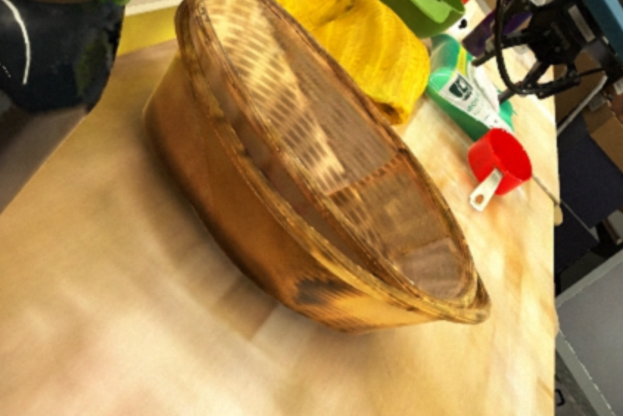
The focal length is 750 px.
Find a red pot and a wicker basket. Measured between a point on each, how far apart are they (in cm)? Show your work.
Red pot: pixel (511, 171), depth ≈ 88.8 cm
Wicker basket: pixel (364, 303), depth ≈ 38.5 cm
Difference across the image ≈ 20.7 cm
Depth difference = 88.8 - 38.5 = 50.3 cm
Straight-line distance = sqrt(difference across the image^2 + depth difference^2) = sqrt(20.7^2 + 50.3^2) = 54.4 cm
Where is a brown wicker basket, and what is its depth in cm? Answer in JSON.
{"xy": [240, 59], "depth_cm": 44.3}
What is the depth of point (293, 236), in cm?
34.4
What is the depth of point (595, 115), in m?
2.795
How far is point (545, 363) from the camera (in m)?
0.656
